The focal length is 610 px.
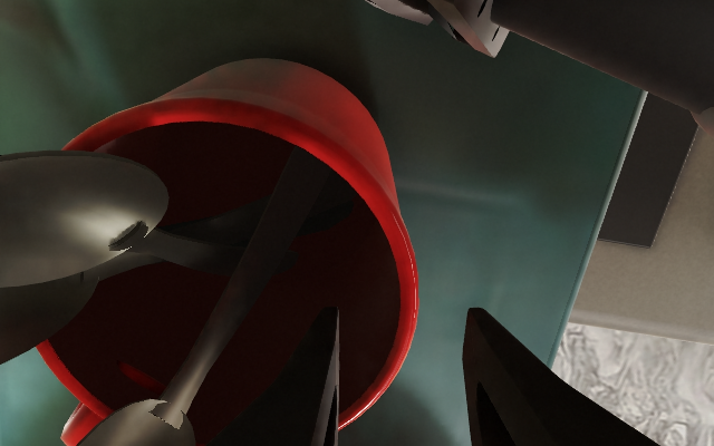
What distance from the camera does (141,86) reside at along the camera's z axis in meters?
0.203

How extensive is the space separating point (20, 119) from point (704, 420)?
3.992ft

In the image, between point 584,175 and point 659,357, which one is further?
point 659,357

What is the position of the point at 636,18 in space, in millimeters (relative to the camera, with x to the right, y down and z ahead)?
(44, -32, 96)

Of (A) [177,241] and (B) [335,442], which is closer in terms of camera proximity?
(B) [335,442]

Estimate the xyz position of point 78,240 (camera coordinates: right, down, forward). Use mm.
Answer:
(-54, 3, 118)

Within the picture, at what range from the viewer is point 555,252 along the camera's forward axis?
224mm

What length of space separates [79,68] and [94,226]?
0.105m

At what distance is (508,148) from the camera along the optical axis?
20.9 centimetres

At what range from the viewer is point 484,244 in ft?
0.733

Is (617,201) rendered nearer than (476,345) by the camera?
No

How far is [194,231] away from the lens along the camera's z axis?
150mm

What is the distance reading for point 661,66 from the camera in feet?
0.333

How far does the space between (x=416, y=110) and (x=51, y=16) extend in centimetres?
12.1

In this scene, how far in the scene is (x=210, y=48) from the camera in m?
0.198

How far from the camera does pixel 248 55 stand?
0.199m

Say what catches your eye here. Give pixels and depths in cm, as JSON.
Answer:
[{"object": "metal spoon", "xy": [225, 316], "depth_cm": 15.2}]

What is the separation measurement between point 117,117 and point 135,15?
0.311 ft
